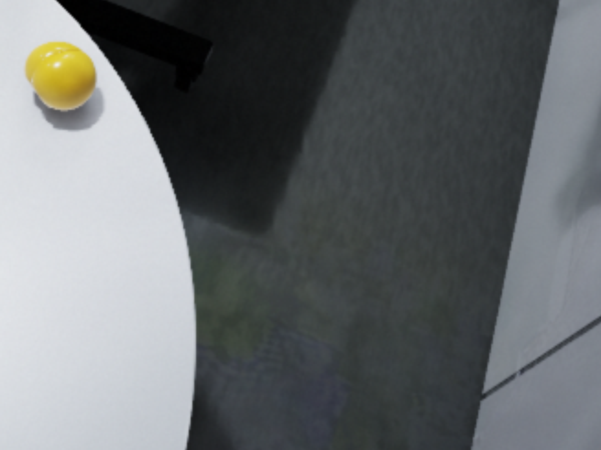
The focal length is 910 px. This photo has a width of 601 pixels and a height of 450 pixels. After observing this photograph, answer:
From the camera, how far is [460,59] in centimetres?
190.8

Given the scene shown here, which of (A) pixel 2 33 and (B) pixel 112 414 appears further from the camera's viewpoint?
(A) pixel 2 33

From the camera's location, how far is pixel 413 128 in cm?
181.1

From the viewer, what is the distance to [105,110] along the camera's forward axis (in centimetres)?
85.2

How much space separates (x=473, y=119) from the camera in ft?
6.07

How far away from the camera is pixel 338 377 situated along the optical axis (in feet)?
5.16

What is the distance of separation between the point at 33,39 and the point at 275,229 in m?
0.84

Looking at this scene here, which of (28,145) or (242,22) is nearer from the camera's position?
(28,145)

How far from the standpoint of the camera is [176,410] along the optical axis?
75.6cm

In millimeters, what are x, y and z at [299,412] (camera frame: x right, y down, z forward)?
(2, 309, 1538)

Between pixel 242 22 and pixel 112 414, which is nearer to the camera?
pixel 112 414

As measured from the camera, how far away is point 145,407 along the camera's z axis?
0.75m

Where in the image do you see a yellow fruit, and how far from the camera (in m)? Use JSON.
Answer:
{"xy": [48, 74], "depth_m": 0.793}

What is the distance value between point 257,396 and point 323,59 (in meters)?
0.70

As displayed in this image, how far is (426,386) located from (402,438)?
0.10 meters

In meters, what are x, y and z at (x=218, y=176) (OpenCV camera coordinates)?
(-0.146, -0.090, 1.684)

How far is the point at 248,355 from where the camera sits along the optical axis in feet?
5.12

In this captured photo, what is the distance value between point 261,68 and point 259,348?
1.854 feet
